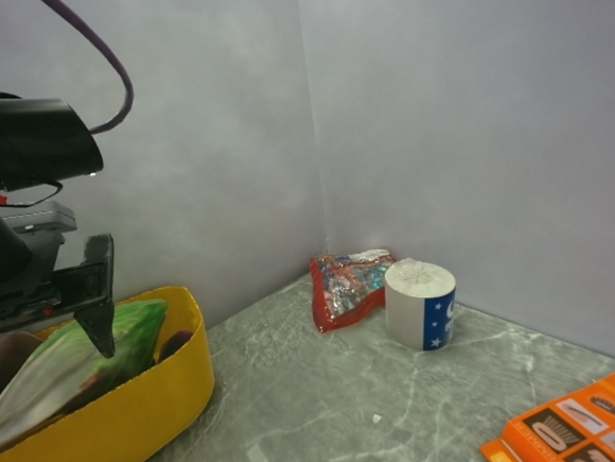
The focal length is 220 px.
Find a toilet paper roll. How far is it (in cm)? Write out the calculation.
Pixel: (409, 284)
Endpoints: (420, 261), (420, 350)
Size in pixels = 350 − 261 = 89 px
Real size ≈ 14.1 cm
Depth = focal length × real size / size in pixels = 220 × 14.1 / 89 = 34.9 cm
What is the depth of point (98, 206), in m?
0.336
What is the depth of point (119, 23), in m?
0.322
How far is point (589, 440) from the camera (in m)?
0.209
